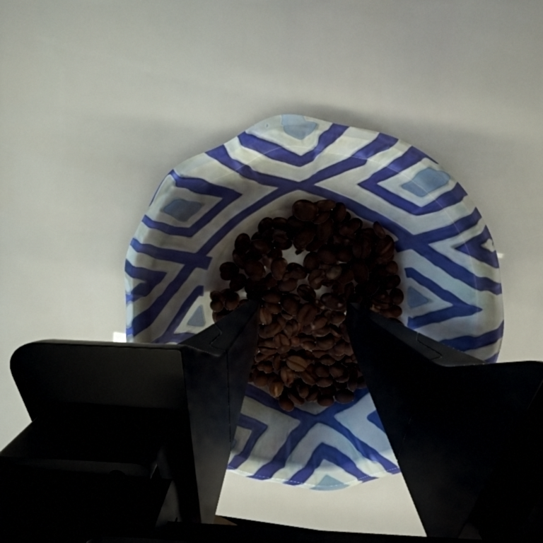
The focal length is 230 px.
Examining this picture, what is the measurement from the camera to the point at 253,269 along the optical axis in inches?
4.41

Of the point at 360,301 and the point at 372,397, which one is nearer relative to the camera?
the point at 372,397

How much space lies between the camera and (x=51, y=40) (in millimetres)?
107

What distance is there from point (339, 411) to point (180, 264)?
0.107m

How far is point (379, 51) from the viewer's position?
0.106 meters

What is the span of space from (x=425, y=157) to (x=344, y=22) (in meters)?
0.079

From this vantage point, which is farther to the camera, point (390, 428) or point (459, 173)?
point (459, 173)

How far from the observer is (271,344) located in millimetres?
120

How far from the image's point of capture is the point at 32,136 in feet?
0.374

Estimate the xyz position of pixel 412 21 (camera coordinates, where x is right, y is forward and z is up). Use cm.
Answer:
(6.3, 10.3, 11.2)

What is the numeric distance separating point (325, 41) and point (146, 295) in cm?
13.7

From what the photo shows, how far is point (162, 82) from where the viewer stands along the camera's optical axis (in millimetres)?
109

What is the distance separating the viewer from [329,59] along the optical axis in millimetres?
106

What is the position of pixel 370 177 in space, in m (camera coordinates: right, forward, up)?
(0.037, 0.087, 0.035)

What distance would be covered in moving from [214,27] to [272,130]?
0.075m

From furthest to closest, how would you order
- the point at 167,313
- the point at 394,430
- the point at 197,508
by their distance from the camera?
the point at 167,313 > the point at 394,430 > the point at 197,508

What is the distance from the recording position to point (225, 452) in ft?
0.213

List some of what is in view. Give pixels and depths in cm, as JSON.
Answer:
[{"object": "coffee bean", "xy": [303, 292], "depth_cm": 11.8}]
